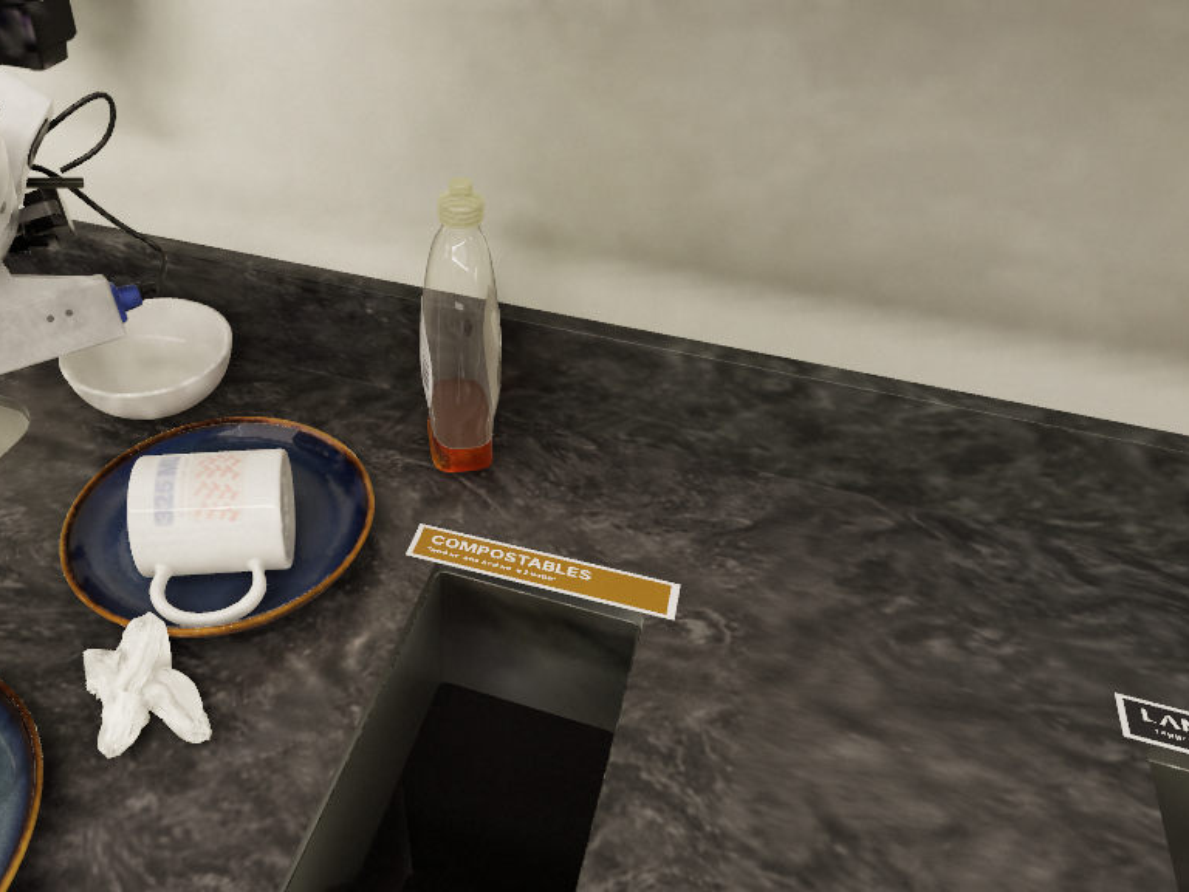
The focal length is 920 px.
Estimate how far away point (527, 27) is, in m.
0.585
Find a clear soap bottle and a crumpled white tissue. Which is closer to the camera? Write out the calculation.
Clear soap bottle: pixel (452, 401), depth ≈ 65.6 cm
Crumpled white tissue: pixel (143, 660), depth ≈ 55.2 cm
Depths: 55.2 < 65.6
Answer: crumpled white tissue
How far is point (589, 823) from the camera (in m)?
1.017
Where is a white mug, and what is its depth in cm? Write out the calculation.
Location: (253, 507)
Edge pixels: (130, 543), (295, 534)
Size in pixels = √((295 − 130)² + (543 − 534)²) = 165 px
True size ≈ 11.3 cm
Depth = focal length × true size / size in pixels = 920 × 11.3 / 165 = 63.0 cm
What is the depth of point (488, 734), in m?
0.979
